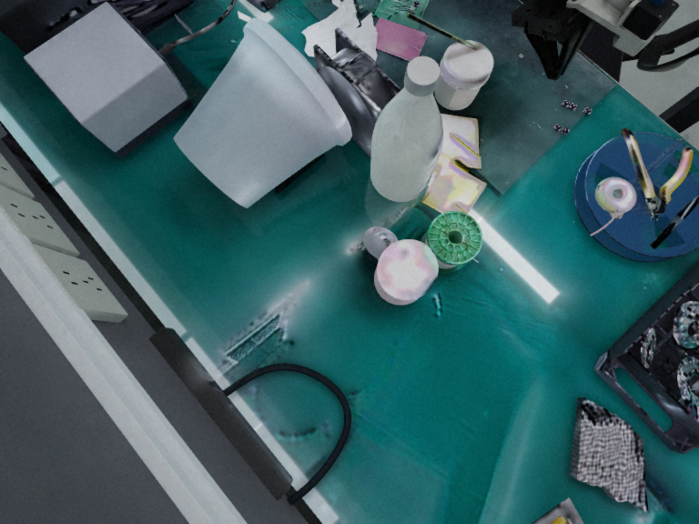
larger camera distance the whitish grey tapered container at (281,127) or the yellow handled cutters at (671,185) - the yellow handled cutters
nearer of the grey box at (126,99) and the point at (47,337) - the point at (47,337)
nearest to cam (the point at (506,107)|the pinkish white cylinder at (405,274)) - the pinkish white cylinder at (405,274)
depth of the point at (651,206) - 50 centimeters
